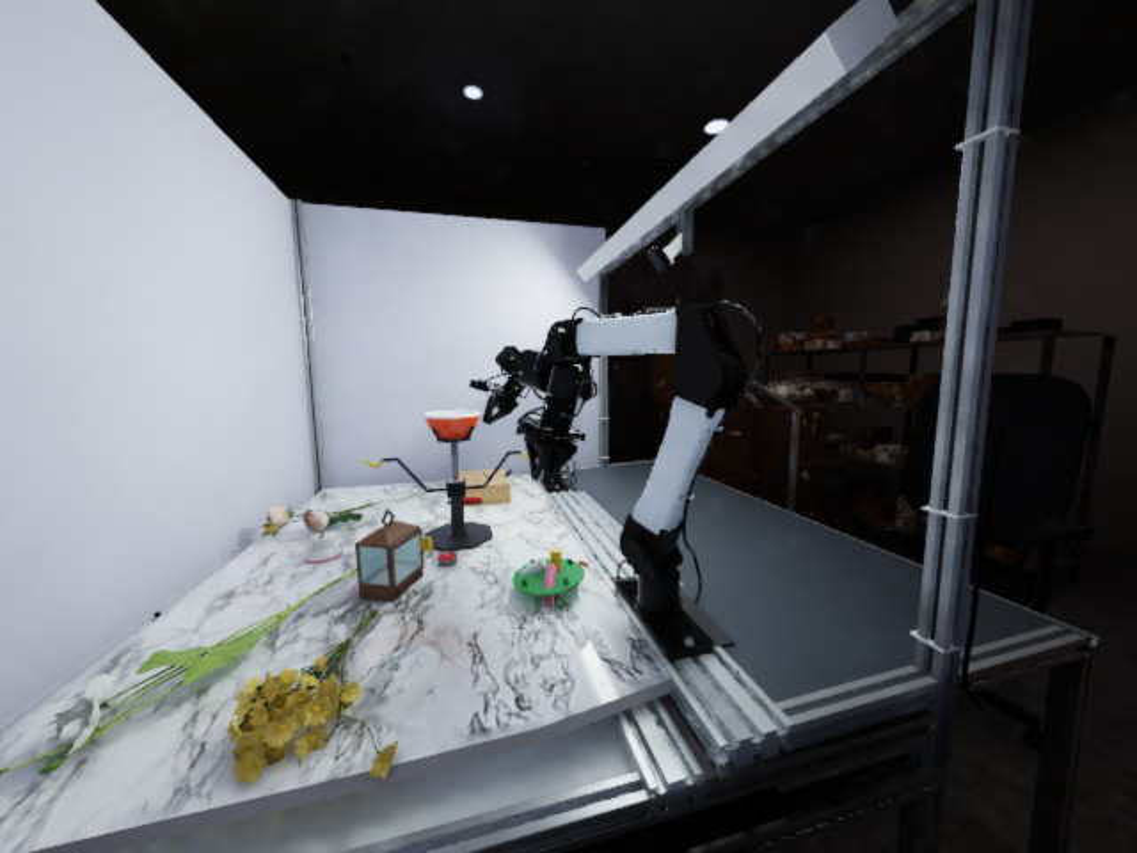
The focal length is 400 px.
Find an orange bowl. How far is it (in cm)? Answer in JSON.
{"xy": [457, 427], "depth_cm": 83.7}
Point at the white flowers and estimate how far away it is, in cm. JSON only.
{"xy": [86, 725], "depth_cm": 39.4}
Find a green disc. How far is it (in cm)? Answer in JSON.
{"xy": [562, 578], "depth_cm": 67.0}
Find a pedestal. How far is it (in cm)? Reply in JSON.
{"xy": [445, 537], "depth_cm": 90.1}
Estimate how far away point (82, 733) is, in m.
0.381
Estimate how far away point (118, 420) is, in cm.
61.6
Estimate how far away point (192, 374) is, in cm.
78.9
